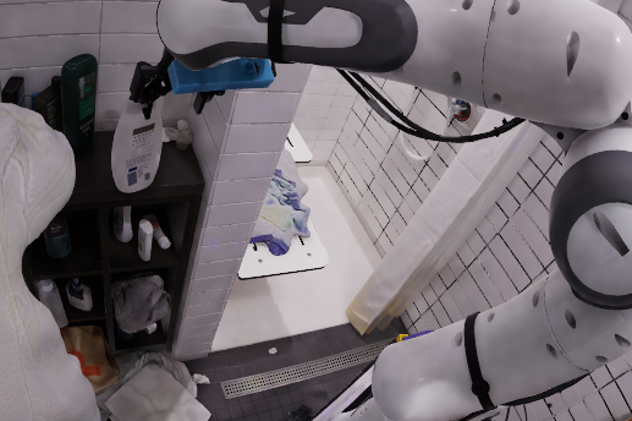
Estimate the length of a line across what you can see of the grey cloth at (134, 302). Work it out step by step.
Real size ≈ 17.3 cm
Edges: (114, 309), (169, 293)
Size in pixels = sqrt((169 - 114)^2 + (309 - 293)^2) = 57 px
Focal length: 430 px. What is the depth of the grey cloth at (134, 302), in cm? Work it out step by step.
Depth = focal length * real size / size in pixels = 430 * 17.3 / 57 = 130.5 cm
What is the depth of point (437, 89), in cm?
30.7
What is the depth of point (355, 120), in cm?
220.6
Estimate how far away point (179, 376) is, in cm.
149.8
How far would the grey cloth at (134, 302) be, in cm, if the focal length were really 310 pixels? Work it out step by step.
Depth = focal length * real size / size in pixels = 310 * 17.3 / 57 = 94.1 cm
